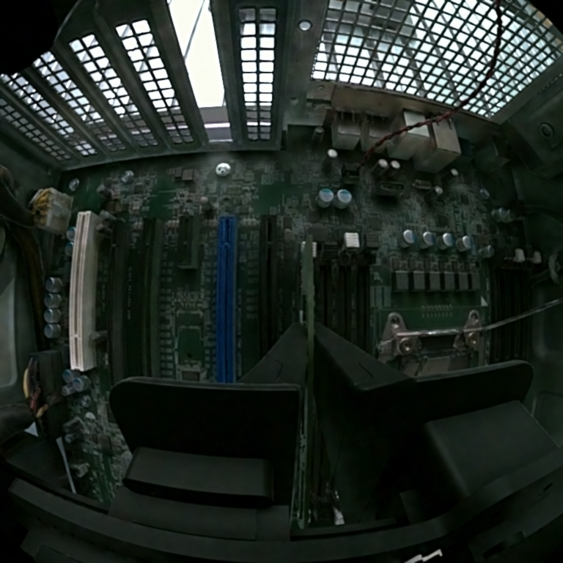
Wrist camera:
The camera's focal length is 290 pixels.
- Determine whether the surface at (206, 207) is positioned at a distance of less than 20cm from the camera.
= yes
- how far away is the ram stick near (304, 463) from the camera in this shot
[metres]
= 0.092
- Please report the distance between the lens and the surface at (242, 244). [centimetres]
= 14.4
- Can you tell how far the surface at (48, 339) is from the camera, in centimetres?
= 13.2
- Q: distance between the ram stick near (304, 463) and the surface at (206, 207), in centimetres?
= 12.3
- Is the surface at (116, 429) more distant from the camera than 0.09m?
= yes
